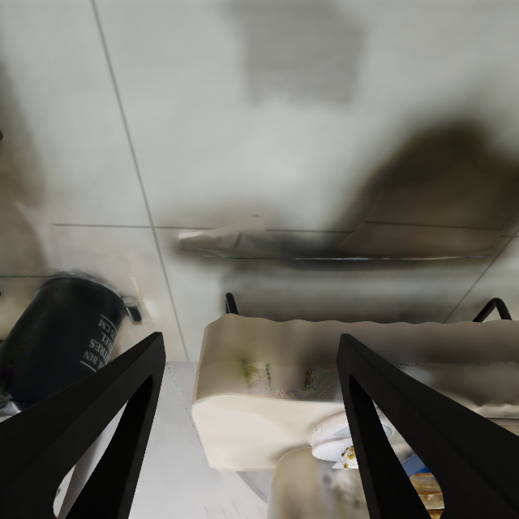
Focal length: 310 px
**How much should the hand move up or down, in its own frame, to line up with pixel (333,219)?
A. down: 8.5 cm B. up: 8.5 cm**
A

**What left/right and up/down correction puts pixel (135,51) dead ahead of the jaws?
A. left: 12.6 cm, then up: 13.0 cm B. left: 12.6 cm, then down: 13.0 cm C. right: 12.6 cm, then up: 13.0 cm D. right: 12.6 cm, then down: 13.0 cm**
A

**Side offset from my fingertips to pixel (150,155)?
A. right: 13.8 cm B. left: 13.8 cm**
B

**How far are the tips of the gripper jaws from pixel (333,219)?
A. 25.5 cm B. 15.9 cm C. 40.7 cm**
C

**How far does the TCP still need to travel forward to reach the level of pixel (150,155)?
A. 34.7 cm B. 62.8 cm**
A

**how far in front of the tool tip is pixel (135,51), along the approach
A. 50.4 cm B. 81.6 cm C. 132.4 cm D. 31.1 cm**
D

